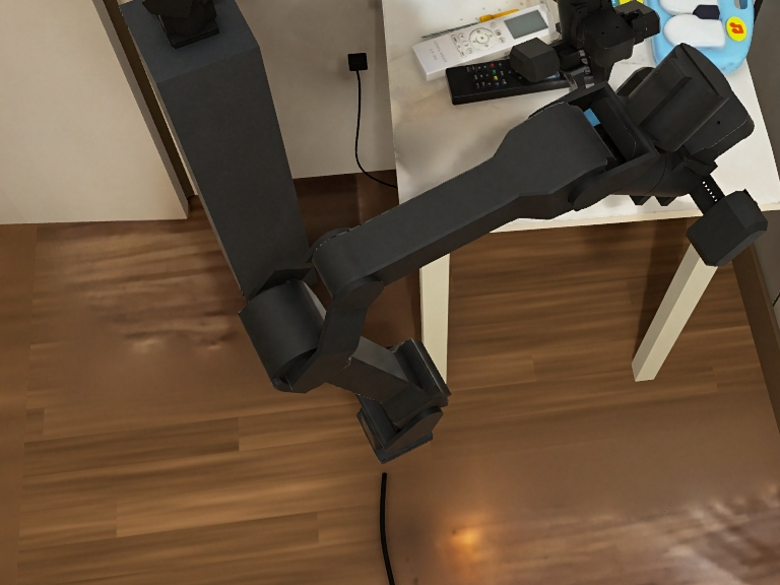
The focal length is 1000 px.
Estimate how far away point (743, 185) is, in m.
1.279
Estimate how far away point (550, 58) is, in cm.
118.8
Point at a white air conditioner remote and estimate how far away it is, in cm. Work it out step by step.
Pixel: (464, 50)
Edge pixels: (418, 63), (553, 19)
Size in pixels = √((553 - 418)² + (63 - 19)²) = 142 px
Actual size ≈ 19.5 cm
Depth = focal length × actual size / size in pixels = 1000 × 19.5 / 142 = 137.3 cm
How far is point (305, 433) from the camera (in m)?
1.839
